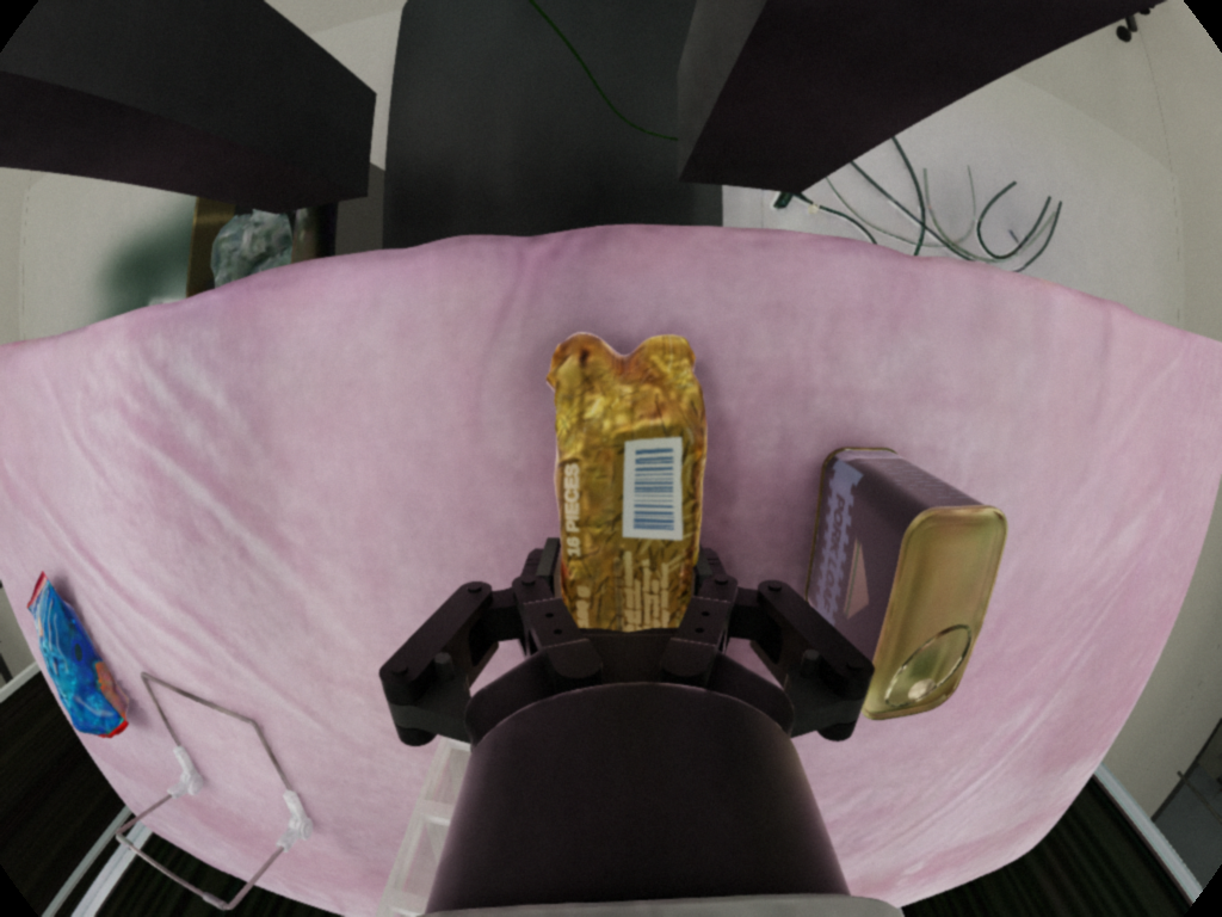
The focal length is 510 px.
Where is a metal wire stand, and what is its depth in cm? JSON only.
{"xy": [300, 829], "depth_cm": 30.6}
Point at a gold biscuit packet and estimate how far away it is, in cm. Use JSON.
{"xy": [660, 426], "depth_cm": 16.6}
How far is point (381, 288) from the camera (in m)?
0.210
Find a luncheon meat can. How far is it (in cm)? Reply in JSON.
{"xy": [880, 578], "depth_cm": 16.5}
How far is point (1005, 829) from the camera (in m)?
0.352
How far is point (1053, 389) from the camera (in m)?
0.218
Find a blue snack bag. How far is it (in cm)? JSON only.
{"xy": [100, 717], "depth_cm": 25.7}
